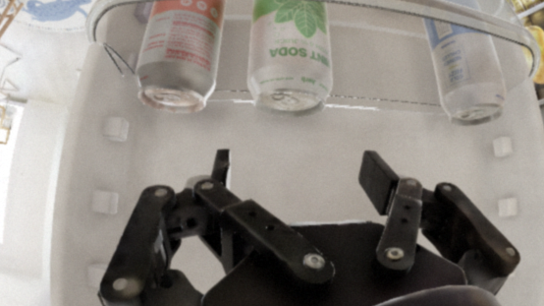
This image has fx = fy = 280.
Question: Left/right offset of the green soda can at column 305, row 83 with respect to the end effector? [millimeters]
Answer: Right 11 millimetres

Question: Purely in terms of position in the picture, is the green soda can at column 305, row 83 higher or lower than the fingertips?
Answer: Higher

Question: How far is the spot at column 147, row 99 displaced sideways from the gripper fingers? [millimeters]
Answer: Left 110 millimetres

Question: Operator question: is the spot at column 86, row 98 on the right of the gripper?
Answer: No

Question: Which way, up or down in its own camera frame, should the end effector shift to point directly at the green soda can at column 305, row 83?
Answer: Up

